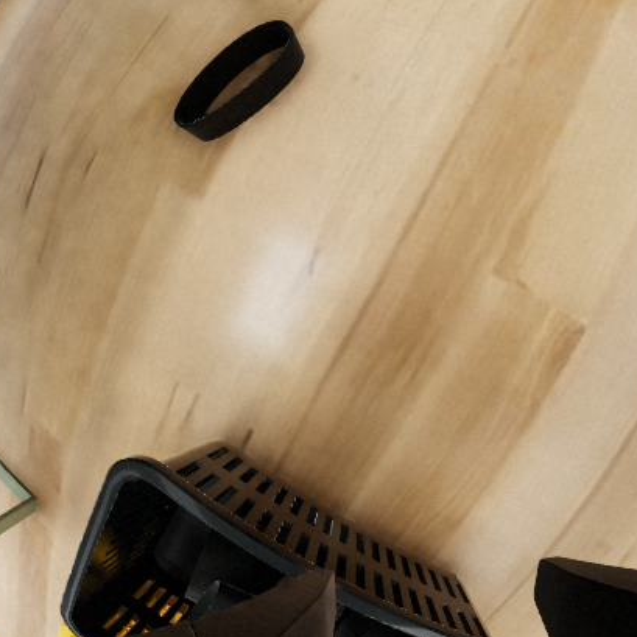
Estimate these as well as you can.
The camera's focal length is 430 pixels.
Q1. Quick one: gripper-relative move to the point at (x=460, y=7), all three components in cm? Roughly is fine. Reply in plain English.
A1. 2cm right, 18cm up and 7cm forward to reach the point at (x=460, y=7).

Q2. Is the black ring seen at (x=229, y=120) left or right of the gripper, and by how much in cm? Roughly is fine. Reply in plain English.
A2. Approximately 7cm left.

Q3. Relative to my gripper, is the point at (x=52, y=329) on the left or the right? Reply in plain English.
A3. Going by the photo, left.

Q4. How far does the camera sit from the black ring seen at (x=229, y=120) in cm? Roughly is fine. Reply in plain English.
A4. 15cm.

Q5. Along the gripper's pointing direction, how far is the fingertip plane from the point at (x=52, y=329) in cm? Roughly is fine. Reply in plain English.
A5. 10cm or so.

